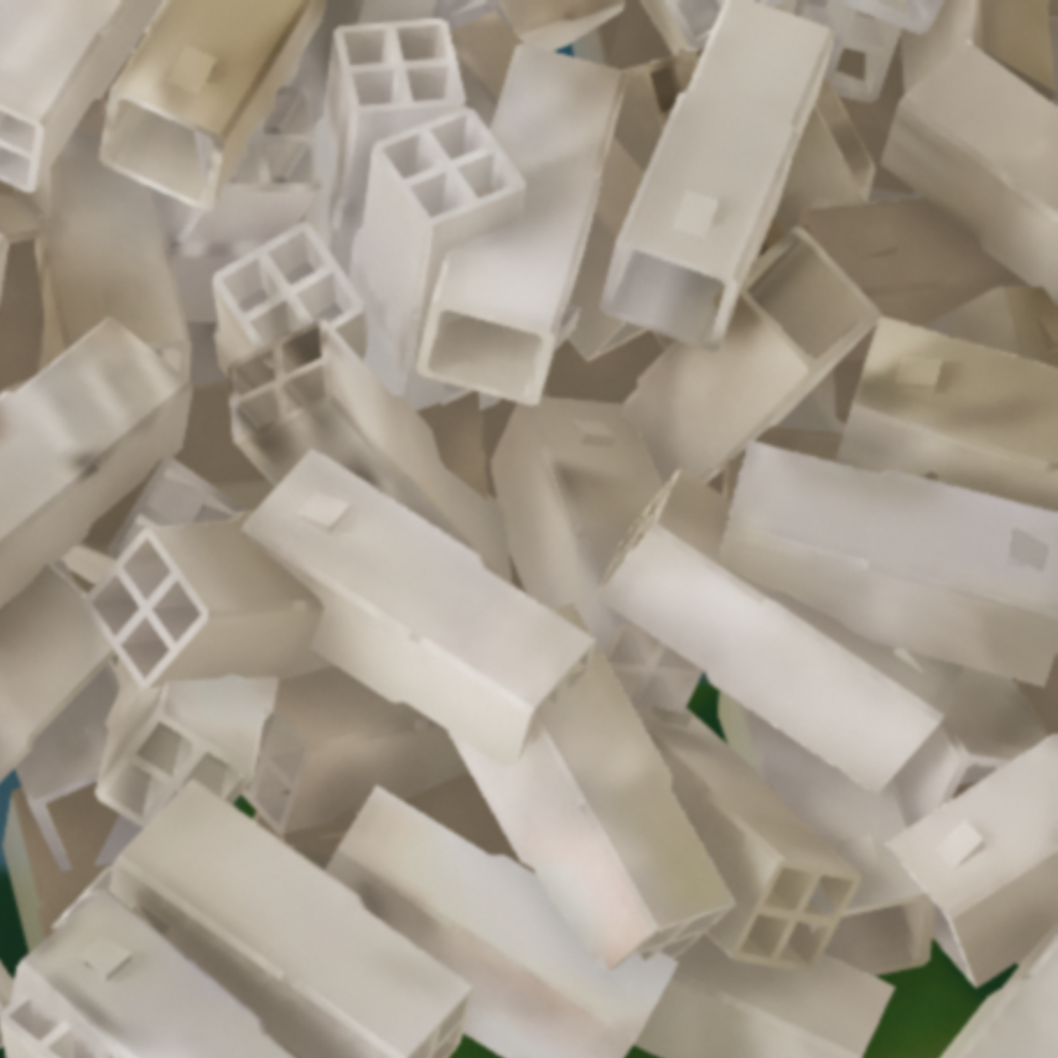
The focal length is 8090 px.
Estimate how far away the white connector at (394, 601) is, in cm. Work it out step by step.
Physical size: about 2.6 cm
Endpoints: (254, 510), (543, 699)
Size in the image = sqrt((543 - 254)^2 + (699 - 510)^2) = 345 px
Depth = focal length * physical size / size in the image = 8090 * 2.6 / 345 = 61.0 cm
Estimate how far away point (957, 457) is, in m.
0.607
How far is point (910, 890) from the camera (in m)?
0.605
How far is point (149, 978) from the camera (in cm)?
58.1
